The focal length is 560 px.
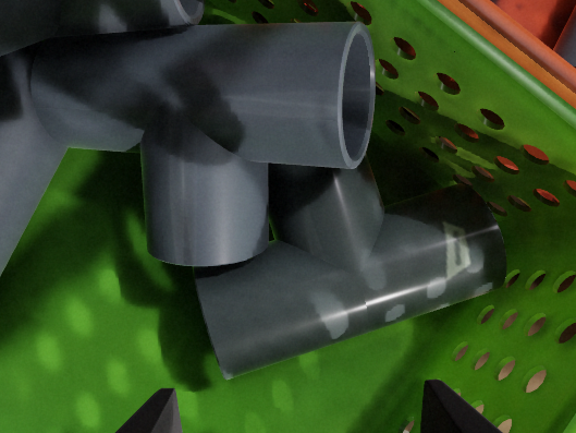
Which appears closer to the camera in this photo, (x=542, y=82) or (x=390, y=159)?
(x=542, y=82)

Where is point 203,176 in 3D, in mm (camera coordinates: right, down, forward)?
(-23, -11, 150)

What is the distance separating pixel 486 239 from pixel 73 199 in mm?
141

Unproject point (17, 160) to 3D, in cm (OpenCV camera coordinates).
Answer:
(-8.1, -1.7, 16.5)

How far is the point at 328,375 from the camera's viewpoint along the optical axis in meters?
0.20

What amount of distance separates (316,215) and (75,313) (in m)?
0.09

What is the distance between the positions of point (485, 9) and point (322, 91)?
4.0cm

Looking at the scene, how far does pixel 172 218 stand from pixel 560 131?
10.1cm

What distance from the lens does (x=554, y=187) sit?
0.15 metres

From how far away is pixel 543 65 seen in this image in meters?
0.12

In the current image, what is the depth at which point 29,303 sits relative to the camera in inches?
7.65

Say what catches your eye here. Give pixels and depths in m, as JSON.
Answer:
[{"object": "grey tee fitting", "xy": [282, 87], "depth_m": 0.133}]

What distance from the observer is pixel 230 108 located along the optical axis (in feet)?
0.46

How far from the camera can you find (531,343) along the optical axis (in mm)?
153

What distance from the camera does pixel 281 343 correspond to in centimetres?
16.6

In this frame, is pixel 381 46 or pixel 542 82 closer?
pixel 542 82

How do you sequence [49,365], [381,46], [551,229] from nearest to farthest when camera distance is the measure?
1. [381,46]
2. [551,229]
3. [49,365]

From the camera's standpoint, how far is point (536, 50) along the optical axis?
4.88 inches
